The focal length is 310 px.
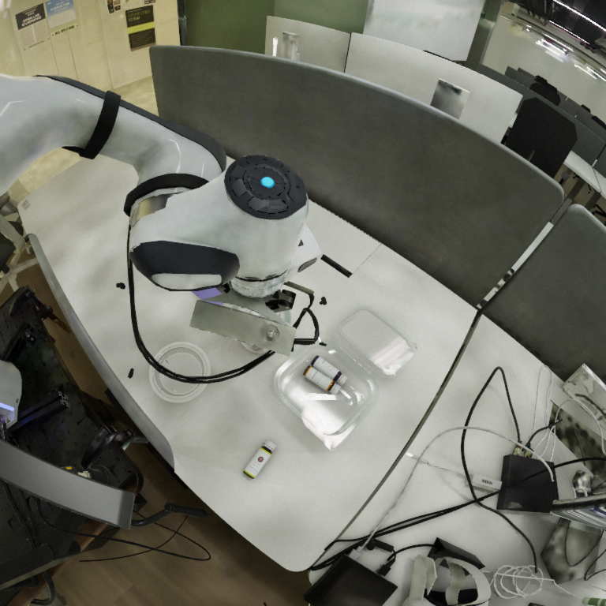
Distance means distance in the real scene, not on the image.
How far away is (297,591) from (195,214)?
1.360 m

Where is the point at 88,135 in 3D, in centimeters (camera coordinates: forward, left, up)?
(20.2, 19.7, 15.4)

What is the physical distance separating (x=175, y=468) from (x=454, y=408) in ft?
1.947

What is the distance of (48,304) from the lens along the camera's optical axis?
4.588 feet

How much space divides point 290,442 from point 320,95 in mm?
811

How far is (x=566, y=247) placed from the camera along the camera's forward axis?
48.5 cm

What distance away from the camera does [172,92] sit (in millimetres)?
1006

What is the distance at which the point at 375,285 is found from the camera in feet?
2.479

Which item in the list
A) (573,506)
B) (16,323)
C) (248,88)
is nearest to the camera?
(573,506)

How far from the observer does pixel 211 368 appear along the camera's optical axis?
602 mm

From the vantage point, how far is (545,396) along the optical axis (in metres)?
0.615

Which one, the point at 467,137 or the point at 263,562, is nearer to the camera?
the point at 467,137

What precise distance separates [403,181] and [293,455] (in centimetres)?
66.8

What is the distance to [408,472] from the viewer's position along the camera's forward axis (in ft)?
1.692

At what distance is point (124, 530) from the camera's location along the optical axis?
2.869 feet

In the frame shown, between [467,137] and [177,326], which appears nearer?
[467,137]

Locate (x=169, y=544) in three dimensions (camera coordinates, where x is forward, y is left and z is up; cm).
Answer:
(88.3, 54.3, -97.8)
